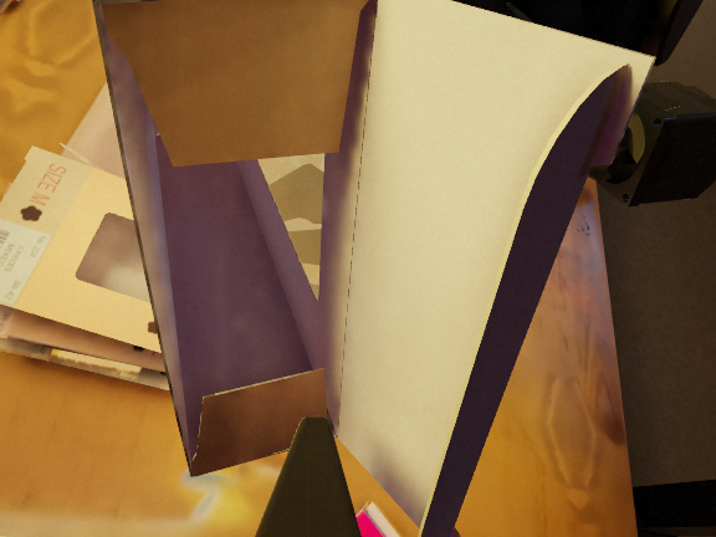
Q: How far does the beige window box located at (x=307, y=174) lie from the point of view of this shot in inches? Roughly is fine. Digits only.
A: 5
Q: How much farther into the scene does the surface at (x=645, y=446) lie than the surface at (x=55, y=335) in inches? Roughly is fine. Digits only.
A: 48
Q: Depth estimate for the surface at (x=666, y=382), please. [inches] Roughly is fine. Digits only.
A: 65
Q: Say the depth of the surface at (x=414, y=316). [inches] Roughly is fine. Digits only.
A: 3
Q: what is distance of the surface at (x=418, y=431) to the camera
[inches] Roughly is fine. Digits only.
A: 4
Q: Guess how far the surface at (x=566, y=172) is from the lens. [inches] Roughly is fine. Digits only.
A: 2
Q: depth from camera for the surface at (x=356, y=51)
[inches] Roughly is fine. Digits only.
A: 3
